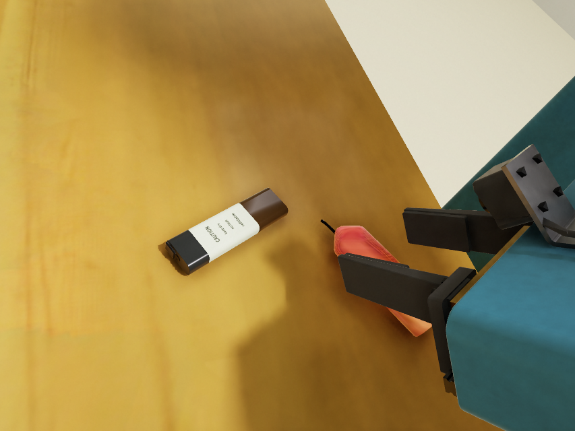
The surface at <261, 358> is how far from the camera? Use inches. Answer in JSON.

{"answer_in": 8.7}

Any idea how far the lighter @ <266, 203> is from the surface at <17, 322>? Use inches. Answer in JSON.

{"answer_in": 6.2}

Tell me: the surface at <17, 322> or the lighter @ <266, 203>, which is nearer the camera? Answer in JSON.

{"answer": "surface at <17, 322>"}

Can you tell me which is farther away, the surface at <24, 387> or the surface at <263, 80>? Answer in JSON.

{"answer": "surface at <263, 80>"}

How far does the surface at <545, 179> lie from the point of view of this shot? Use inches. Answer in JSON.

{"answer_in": 6.7}

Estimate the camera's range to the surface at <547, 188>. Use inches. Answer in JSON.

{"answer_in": 6.7}

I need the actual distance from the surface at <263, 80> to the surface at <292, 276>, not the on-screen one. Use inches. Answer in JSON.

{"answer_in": 7.9}

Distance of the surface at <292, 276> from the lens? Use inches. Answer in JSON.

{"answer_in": 10.1}

